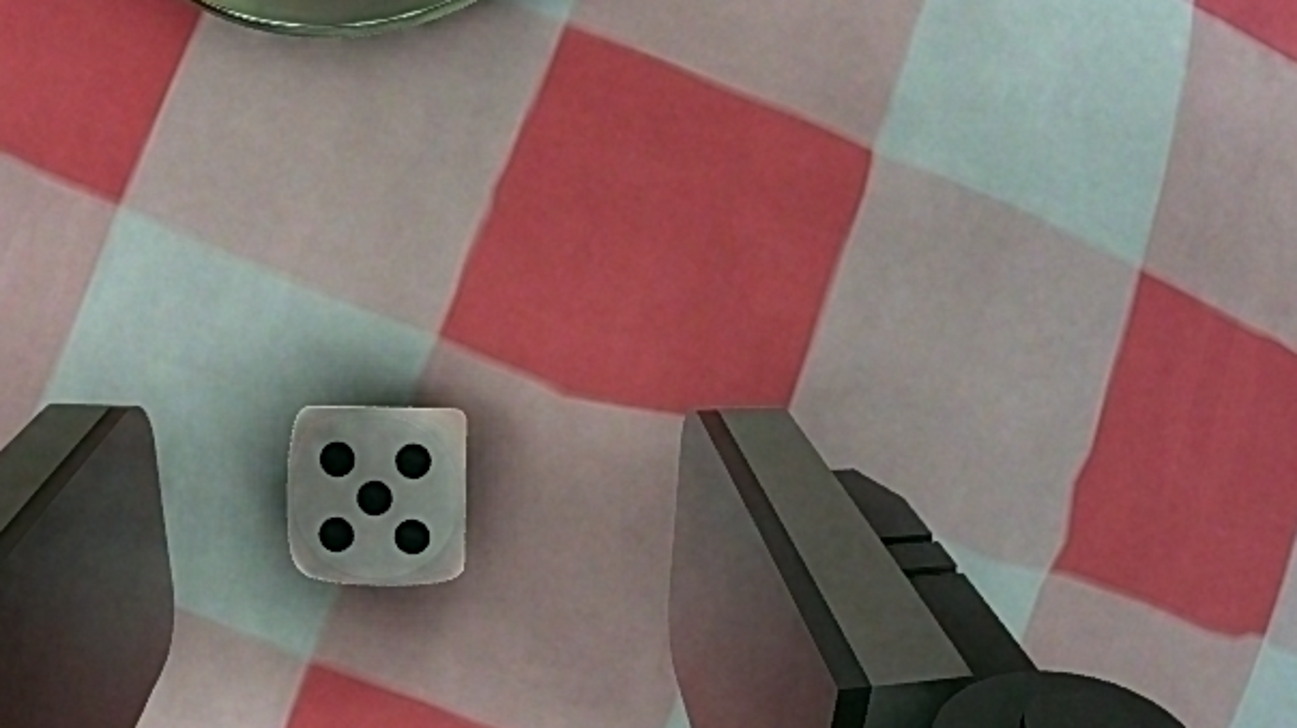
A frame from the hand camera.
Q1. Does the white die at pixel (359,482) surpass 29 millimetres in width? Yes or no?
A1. No

